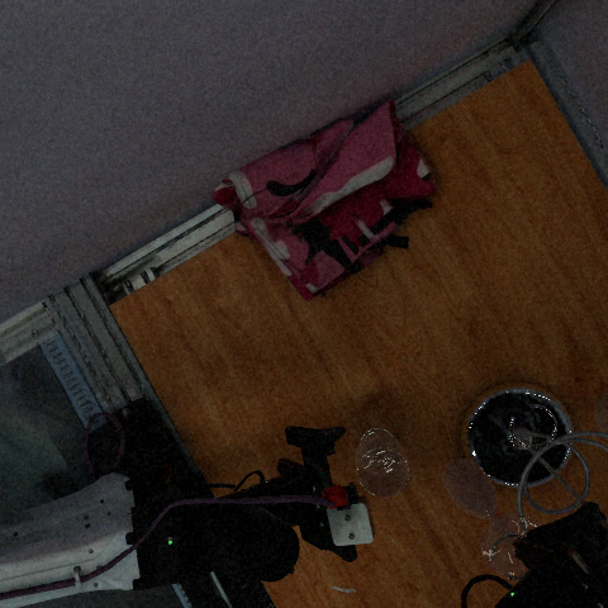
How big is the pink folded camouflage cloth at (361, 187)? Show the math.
Real span ≈ 25.4 cm
Edges: (261, 243), (422, 154)
Span in the image = sqrt((422 - 261)^2 + (243 - 154)^2) = 184 px
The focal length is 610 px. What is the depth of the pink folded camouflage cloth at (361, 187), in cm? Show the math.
Distance from the camera = focal length * real span / span in the image = 610 * 25.4 / 184 = 84.2 cm
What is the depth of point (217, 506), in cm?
65.7
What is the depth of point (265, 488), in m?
0.68
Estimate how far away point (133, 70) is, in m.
0.37
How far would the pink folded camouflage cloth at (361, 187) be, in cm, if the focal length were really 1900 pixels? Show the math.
Distance from the camera = focal length * real span / span in the image = 1900 * 25.4 / 184 = 262.3 cm
